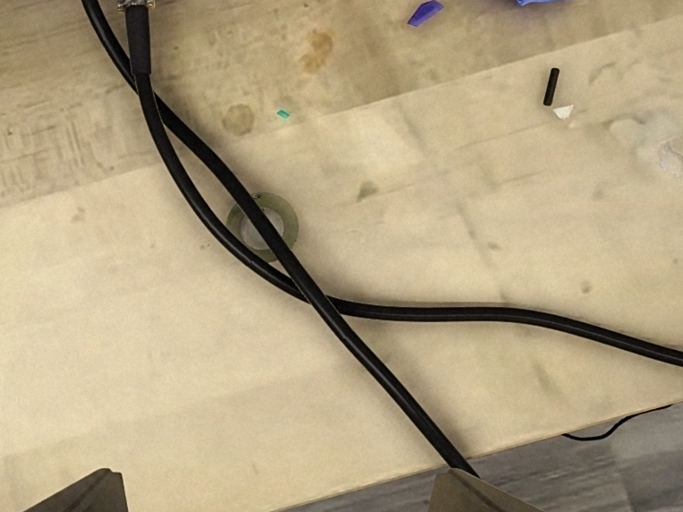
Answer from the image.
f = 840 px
Checking: how far is the point at (383, 90) from my camera right now (cm)? A rough figure will do. -> 32 centimeters.
Does the hand's line of travel pass the point at (383, 90) at a distance of 5 centimeters or less? -> No.
